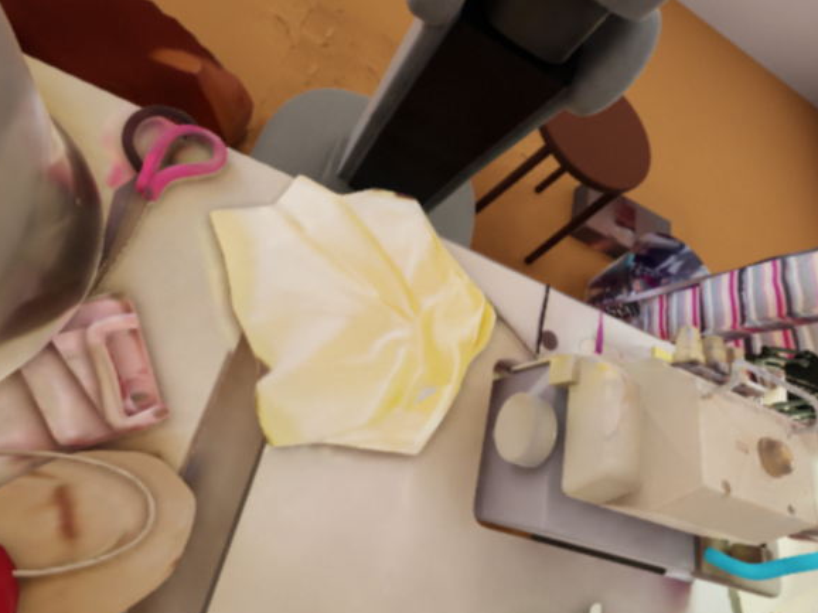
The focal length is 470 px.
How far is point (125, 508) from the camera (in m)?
0.343
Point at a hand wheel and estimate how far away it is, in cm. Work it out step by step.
Pixel: (517, 428)
Edges: (515, 462), (536, 397)
Size in the image = √((536 − 515)² + (462 − 397)²) = 68 px
Real size ≈ 6.2 cm
Distance from the camera = focal length × real size / size in the image = 470 × 6.2 / 68 = 42.9 cm
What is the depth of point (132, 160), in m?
0.439
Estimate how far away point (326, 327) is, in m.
0.458
